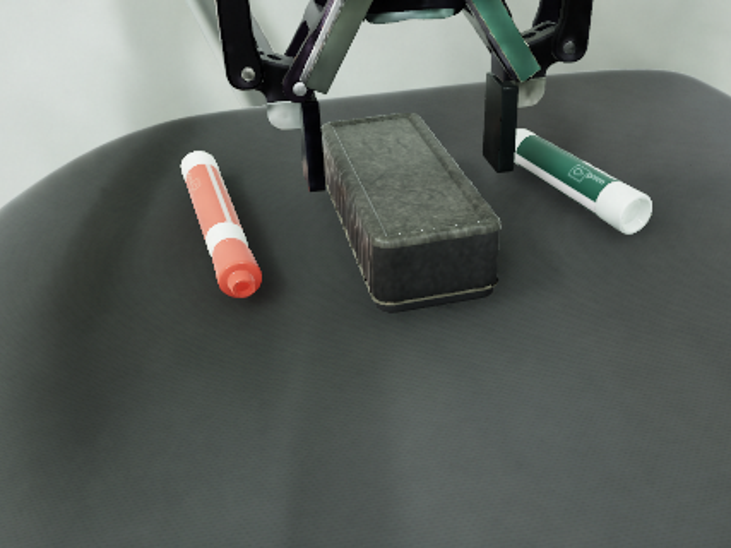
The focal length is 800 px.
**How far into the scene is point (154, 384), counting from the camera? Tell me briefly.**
Roughly 27.9 cm.

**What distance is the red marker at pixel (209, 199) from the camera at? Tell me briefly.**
The red marker at pixel (209, 199) sits about 36.1 cm away.

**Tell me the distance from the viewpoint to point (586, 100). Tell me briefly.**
48.0 cm.

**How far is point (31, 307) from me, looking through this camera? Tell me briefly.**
About 33.4 cm from the camera.

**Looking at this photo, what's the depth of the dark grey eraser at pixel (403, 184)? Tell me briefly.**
Close to 32.9 cm.

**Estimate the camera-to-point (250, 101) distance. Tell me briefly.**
About 54.7 cm.

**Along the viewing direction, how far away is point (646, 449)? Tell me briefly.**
Somewhere near 22.8 cm.

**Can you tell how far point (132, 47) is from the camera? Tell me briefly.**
61.2 cm, roughly.

